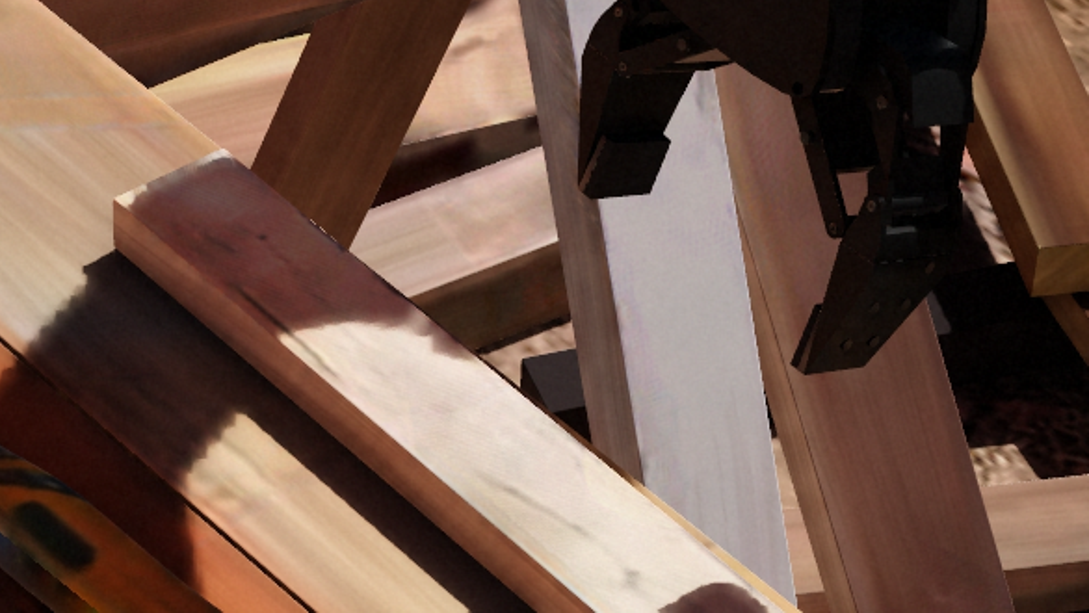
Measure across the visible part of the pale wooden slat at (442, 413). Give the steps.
Physical size: about 5.2 cm
Edges: (386, 480), (483, 364)
Apparent size = sqrt((483 - 386)^2 + (480 - 364)^2) = 151 px
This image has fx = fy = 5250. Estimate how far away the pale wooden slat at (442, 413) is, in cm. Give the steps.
Distance from the camera = focal length * physical size / apparent size = 5250 * 5.2 / 151 = 180.8 cm
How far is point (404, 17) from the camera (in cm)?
240.0
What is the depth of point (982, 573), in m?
2.25
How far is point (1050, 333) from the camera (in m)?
2.78
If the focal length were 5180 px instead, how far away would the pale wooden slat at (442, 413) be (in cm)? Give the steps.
Distance from the camera = focal length * physical size / apparent size = 5180 * 5.2 / 151 = 178.4 cm
